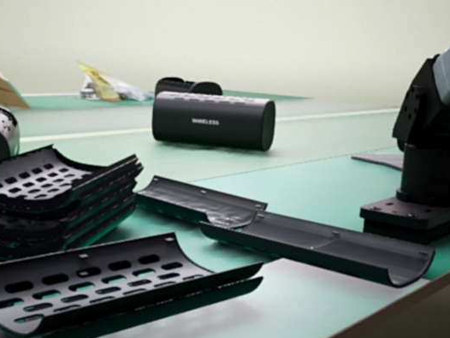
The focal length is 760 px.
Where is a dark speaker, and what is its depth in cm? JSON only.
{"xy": [171, 109], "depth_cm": 133.4}
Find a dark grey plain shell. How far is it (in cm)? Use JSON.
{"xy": [295, 243], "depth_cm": 68.7}
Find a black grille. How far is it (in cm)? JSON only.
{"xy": [138, 318], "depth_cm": 44.8}
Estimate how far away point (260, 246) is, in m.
0.639
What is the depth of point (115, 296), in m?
0.494
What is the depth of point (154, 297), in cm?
45.6
